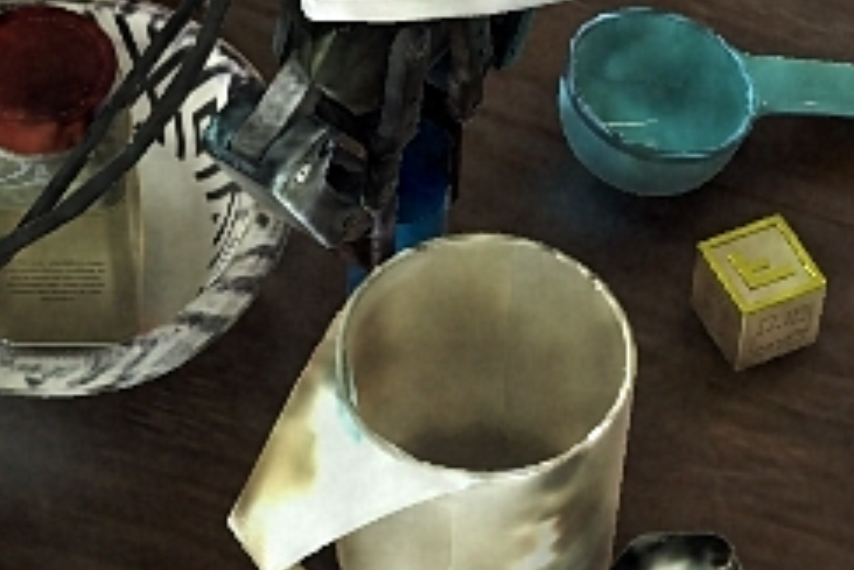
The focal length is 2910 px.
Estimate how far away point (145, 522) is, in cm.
84.2
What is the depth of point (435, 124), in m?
0.832
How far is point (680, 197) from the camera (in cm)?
92.3
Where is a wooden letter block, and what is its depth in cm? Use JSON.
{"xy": [771, 288], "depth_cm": 86.8}
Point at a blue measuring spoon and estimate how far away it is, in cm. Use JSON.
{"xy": [649, 78], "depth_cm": 93.6}
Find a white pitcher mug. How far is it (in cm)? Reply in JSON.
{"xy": [498, 410], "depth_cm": 84.6}
